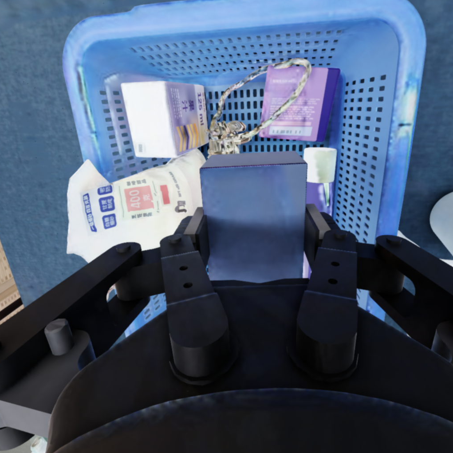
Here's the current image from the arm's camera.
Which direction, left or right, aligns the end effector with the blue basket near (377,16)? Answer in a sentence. With the gripper as reference, the blue basket near (377,16) sits to the right.
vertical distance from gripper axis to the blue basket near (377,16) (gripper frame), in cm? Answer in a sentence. For the arm to point straight at the blue basket near (377,16), its up/down shift in the gripper's own frame is 11.5 cm up.
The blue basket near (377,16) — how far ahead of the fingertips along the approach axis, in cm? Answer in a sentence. Projected onto the approach axis, the distance from the fingertips to the blue basket near (377,16) comes to 7.6 cm.
